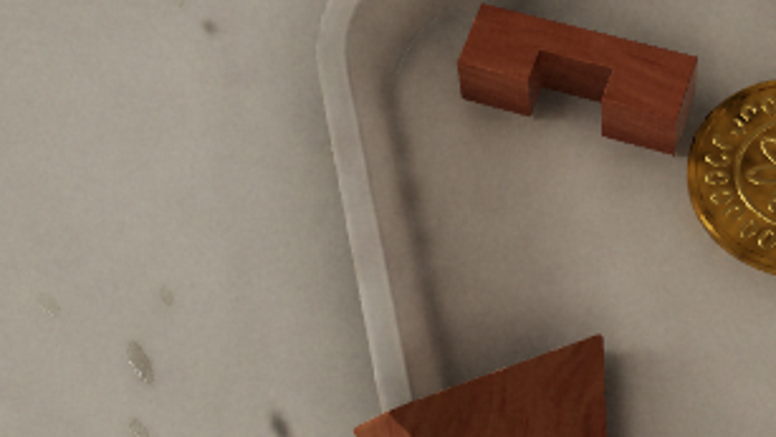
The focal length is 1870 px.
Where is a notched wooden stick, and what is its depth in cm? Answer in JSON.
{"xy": [628, 92], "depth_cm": 29.1}
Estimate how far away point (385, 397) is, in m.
0.268
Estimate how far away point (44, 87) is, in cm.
32.7
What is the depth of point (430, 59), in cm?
31.4
